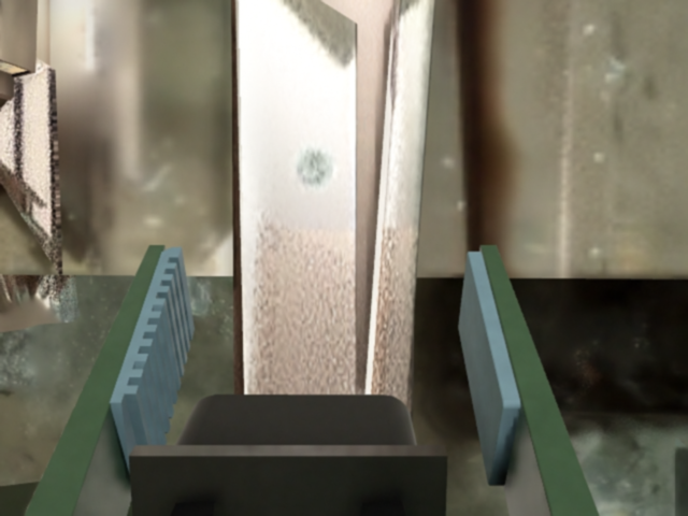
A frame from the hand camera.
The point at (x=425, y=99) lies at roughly 18.7 cm from the camera.
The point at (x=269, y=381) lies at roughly 18.4 cm from the camera.
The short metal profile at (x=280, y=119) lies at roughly 18.1 cm from the camera.
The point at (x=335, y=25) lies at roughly 18.1 cm from the camera.
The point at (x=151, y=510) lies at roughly 6.3 cm from the camera.
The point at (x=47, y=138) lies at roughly 21.7 cm from the camera.
